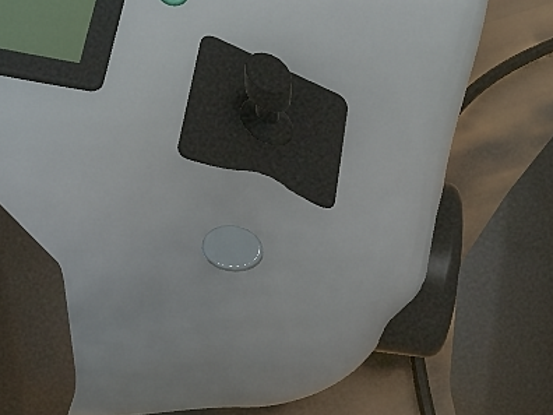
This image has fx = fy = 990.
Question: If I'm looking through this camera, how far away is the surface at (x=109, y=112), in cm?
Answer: The camera is 14.6 centimeters from the surface at (x=109, y=112).

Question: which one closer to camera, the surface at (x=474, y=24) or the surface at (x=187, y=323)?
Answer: That would be the surface at (x=187, y=323).

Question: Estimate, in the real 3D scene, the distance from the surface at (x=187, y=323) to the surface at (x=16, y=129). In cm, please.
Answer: Straight line: 3.8 centimeters.

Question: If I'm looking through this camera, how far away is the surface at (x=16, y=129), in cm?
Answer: 14.5 centimeters from the camera.

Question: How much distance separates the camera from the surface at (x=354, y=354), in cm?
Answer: 14.7 centimeters from the camera.

